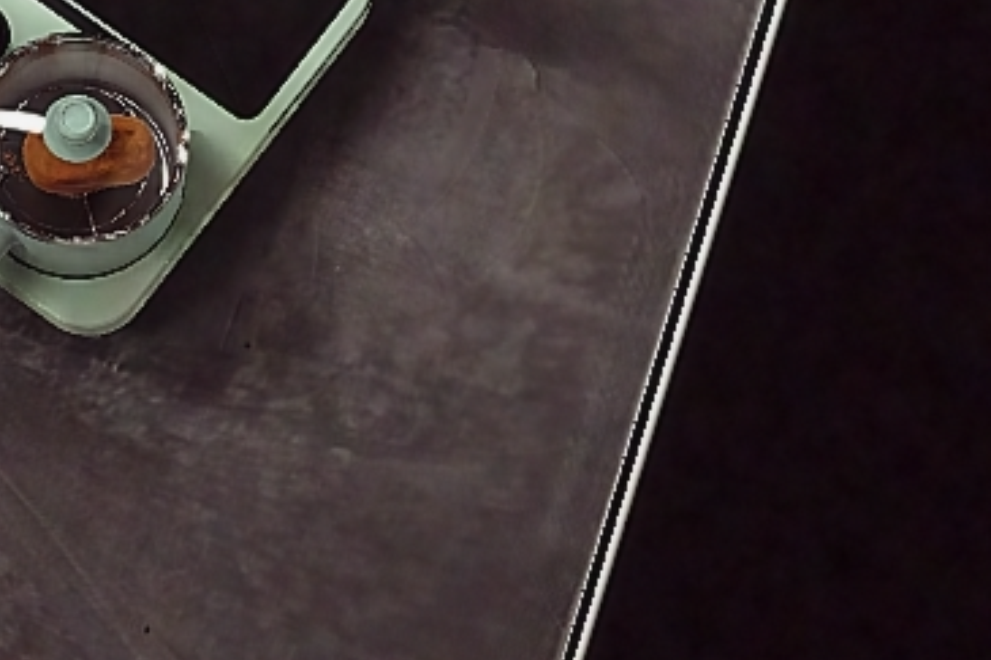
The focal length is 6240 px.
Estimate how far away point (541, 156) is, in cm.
458.4
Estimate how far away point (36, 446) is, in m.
4.51
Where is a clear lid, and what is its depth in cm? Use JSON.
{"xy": [80, 101], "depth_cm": 440.0}
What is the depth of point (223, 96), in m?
4.55
